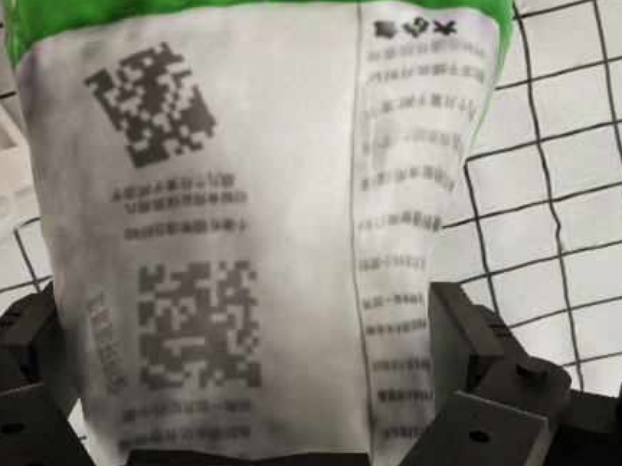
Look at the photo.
<question>Is the point at (268, 110) more distant from the camera than 0.06 m?</question>
<answer>yep</answer>
<question>What's the camera depth reading for the point at (428, 68)?</question>
<answer>0.112 m</answer>
<question>Determine whether the point at (128, 297) is positioned at a distance of less than 0.2 m from the camera.</question>
<answer>yep</answer>
